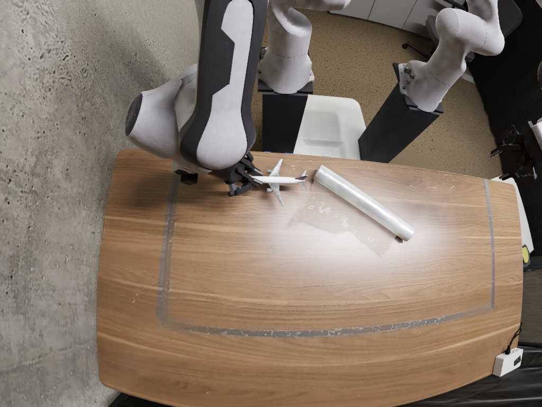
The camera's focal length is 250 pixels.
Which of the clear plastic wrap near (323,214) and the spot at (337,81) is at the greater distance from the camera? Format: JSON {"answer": "spot at (337,81)"}
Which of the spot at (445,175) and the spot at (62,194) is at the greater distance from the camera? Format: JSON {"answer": "spot at (445,175)"}
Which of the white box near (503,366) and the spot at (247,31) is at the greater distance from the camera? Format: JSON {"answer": "white box near (503,366)"}
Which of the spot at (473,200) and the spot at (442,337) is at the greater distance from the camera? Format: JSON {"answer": "spot at (473,200)"}
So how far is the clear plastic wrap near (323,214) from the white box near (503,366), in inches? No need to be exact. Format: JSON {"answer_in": 35}
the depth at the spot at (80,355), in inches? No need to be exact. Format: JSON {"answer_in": 18}
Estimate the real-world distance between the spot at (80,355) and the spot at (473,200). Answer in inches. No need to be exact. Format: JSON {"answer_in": 51}
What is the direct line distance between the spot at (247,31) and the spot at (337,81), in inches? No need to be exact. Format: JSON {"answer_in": 73}
